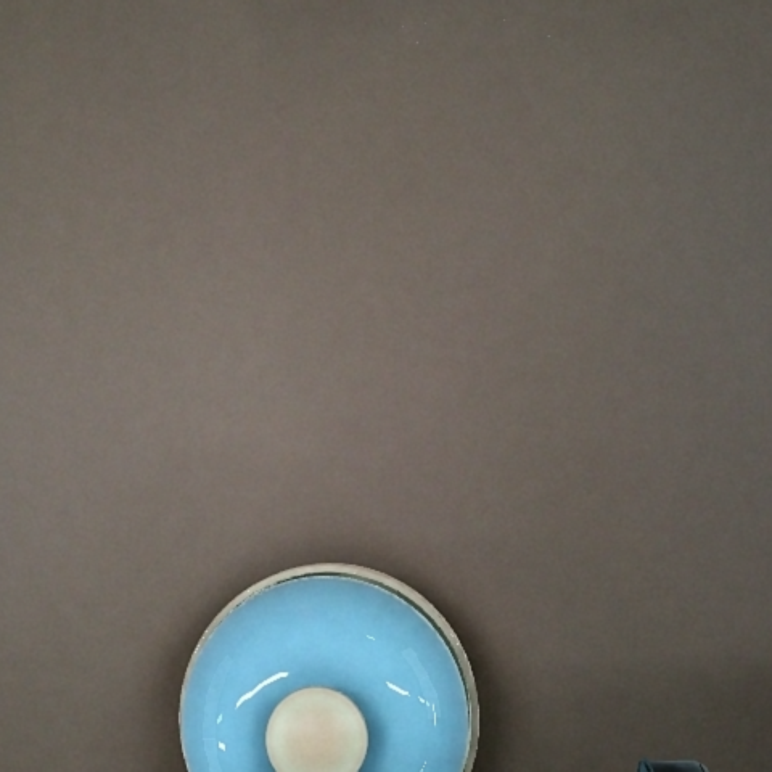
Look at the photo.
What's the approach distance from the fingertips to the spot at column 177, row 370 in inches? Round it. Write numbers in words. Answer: five inches
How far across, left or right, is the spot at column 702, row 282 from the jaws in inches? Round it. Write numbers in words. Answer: three inches right
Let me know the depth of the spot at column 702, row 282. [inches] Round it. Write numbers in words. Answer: eleven inches
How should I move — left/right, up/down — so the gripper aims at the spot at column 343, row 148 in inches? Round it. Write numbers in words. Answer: zero inches right and four inches up
